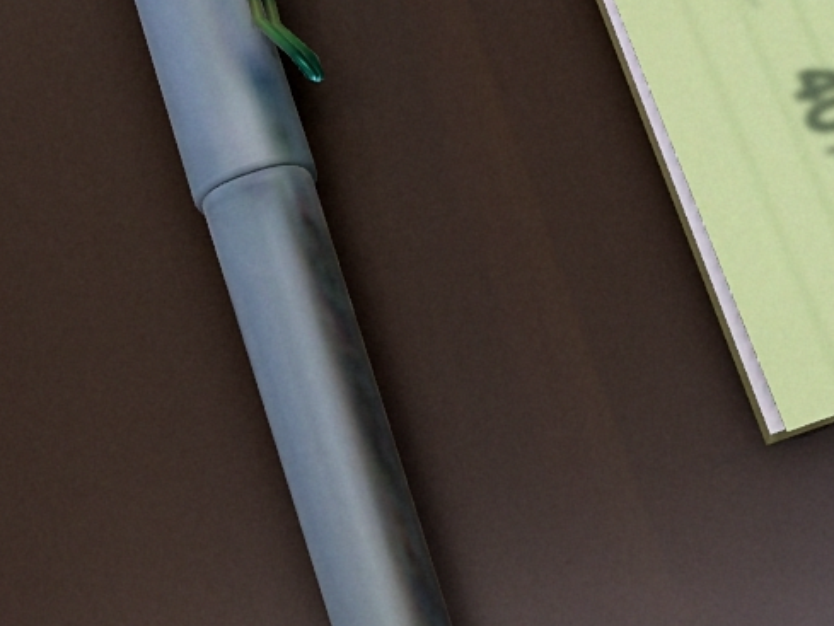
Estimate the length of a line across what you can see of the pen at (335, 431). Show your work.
Physical size ≈ 1.1 cm
Edges: (278, 450), (386, 416)
Apparent size = √((386 - 278)² + (450 - 416)²) = 113 px
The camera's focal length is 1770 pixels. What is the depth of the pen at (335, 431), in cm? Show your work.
Distance from the camera = focal length × physical size / apparent size = 1770 × 1.1 / 113 = 17.2 cm
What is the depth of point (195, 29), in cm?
19.0
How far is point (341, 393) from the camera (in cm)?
17.6
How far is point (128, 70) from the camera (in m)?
0.205
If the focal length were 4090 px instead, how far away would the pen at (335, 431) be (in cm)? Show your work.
Distance from the camera = focal length × physical size / apparent size = 4090 × 1.1 / 113 = 39.8 cm
